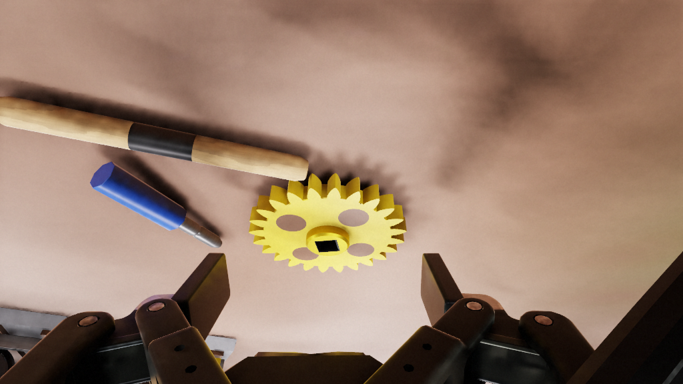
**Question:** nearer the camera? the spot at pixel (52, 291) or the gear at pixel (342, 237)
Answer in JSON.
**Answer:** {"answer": "gear at pixel (342, 237)"}

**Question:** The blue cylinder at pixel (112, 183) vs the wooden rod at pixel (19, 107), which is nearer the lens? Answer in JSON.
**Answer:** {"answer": "wooden rod"}

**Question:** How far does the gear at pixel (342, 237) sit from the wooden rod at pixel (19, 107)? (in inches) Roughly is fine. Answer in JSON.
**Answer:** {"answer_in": 5}

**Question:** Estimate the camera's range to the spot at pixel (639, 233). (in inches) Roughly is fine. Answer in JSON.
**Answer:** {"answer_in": 8}

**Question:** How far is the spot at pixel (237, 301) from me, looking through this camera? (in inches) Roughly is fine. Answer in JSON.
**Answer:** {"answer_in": 11}

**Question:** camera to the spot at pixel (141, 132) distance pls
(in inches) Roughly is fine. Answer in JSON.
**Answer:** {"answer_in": 5}

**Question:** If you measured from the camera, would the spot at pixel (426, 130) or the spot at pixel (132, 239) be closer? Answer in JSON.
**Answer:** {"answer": "spot at pixel (426, 130)"}

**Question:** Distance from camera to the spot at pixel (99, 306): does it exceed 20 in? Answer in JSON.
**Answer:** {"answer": false}

